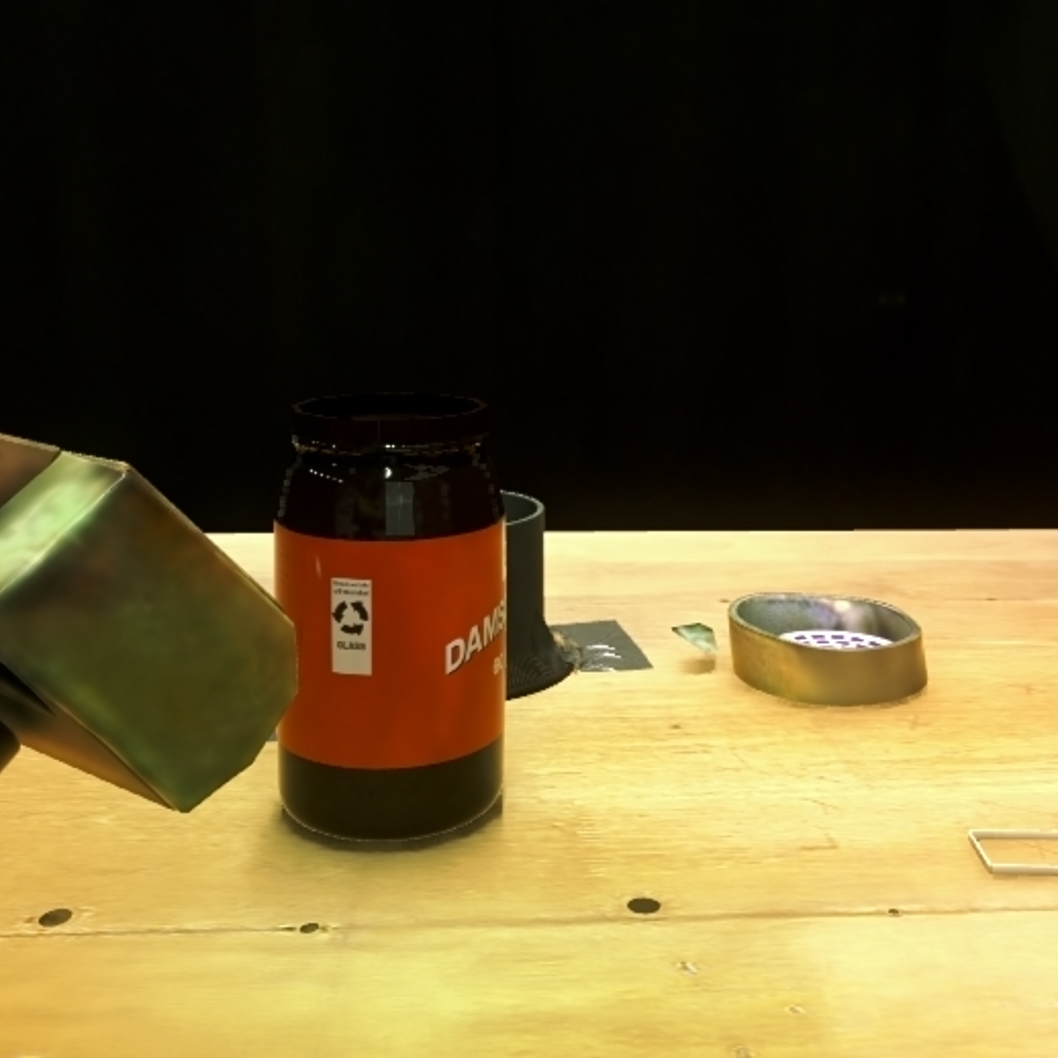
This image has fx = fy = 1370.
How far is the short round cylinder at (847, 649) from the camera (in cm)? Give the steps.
Physical size ~ 7.8 cm
Edge pixels: (731, 649), (925, 649)
Apparent size = 925 - 731 = 194 px
Depth = focal length * physical size / apparent size = 1370 * 7.8 / 194 = 55.1 cm
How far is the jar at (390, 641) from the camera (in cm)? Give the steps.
Physical size ~ 14.2 cm
Edge pixels: (390, 392), (390, 841)
Apparent size = 841 - 392 = 449 px
Depth = focal length * physical size / apparent size = 1370 * 14.2 / 449 = 43.3 cm
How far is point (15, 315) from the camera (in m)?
1.03
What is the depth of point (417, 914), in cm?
37.4
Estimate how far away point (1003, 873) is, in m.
0.40
